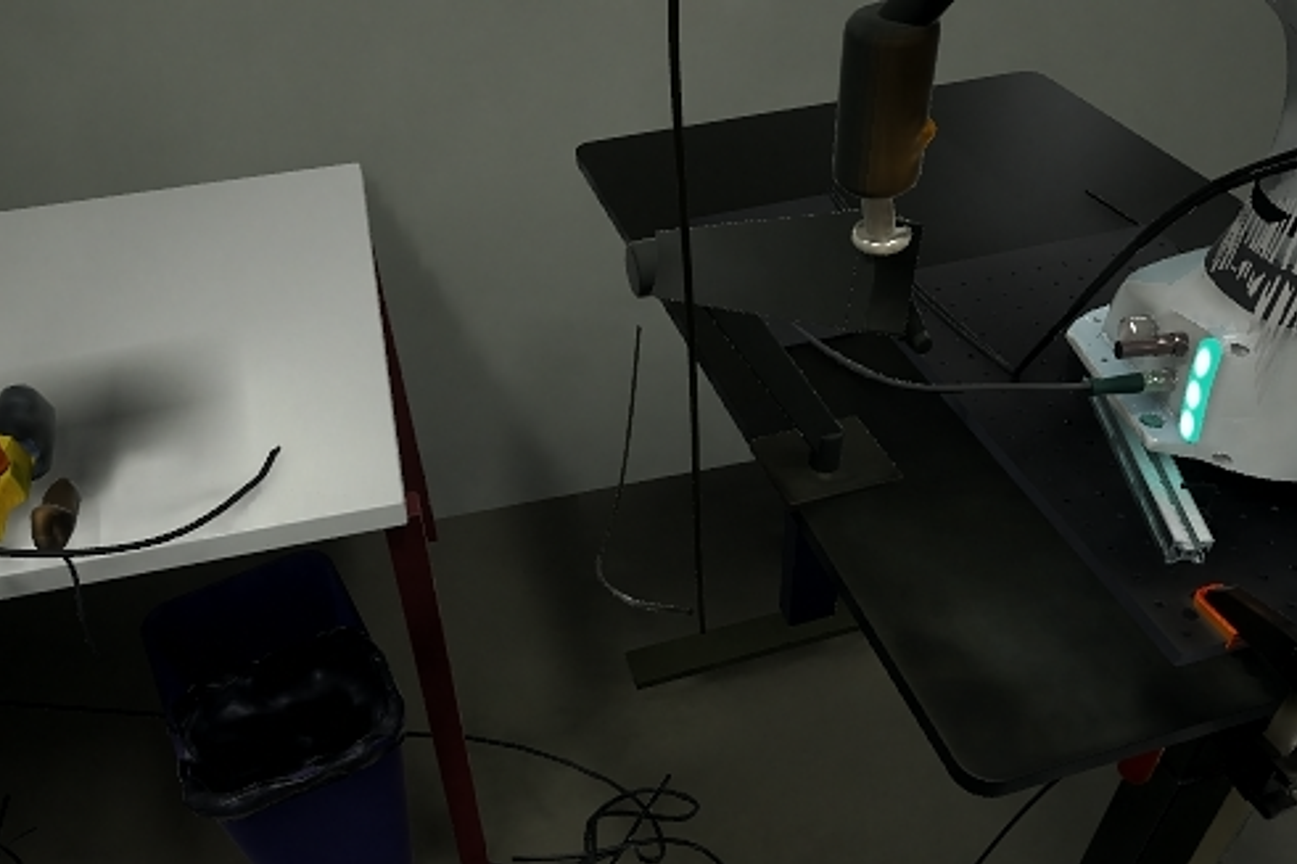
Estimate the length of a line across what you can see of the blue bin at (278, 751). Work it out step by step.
True span ≈ 26.1 cm
Edge pixels: (182, 789), (406, 703)
Apparent span = √((406 − 182)² + (789 − 703)²) = 240 px
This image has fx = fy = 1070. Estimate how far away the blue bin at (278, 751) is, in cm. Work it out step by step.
Depth = focal length × true span ÷ apparent span = 1070 × 26.1 ÷ 240 = 116.4 cm
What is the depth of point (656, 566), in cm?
196.4
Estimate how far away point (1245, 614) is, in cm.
64.1
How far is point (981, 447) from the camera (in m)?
0.81
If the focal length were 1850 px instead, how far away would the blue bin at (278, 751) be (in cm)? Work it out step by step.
Depth = focal length × true span ÷ apparent span = 1850 × 26.1 ÷ 240 = 201.2 cm
